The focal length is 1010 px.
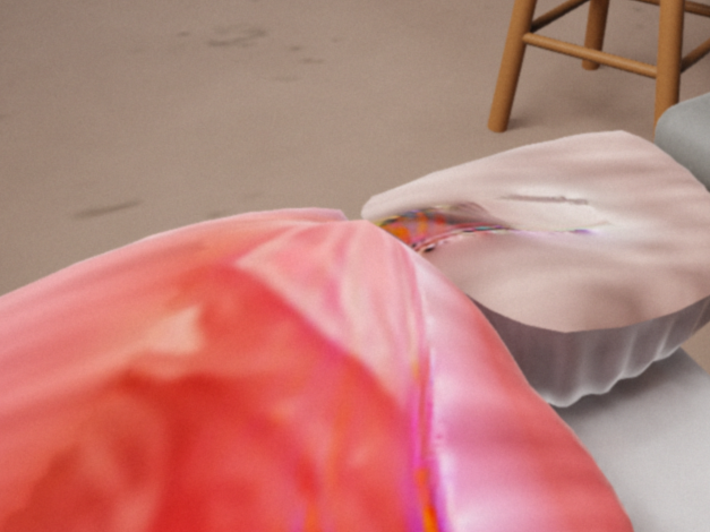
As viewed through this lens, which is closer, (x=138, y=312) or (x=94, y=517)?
(x=94, y=517)

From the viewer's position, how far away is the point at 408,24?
6.237ft

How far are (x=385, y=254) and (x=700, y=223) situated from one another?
0.202m

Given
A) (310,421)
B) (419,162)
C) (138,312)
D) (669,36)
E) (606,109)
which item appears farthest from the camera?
(606,109)

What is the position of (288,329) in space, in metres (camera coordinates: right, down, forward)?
(-0.023, 0.022, 0.351)

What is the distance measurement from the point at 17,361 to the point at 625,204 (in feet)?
1.013

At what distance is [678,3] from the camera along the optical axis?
49.78 inches

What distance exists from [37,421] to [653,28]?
1698 millimetres

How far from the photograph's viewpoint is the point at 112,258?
40.5cm

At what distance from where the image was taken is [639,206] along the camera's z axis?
51.3 cm

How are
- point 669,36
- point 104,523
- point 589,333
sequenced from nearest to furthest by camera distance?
point 104,523 → point 589,333 → point 669,36

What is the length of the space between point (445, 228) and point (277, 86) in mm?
1297

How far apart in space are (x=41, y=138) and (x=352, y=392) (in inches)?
54.08

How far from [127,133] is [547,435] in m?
1.344

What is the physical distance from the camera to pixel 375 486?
32.2 cm

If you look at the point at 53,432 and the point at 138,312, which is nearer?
the point at 53,432

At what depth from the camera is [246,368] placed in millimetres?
342

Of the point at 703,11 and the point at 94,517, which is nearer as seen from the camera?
the point at 94,517

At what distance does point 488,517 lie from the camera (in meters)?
0.320

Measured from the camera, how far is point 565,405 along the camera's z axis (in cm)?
47.2

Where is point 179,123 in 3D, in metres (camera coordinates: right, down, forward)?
(-0.278, -0.226, 1.615)

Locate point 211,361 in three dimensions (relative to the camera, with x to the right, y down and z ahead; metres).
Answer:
(-0.048, 0.032, 0.343)

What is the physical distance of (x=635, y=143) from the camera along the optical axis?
559 mm
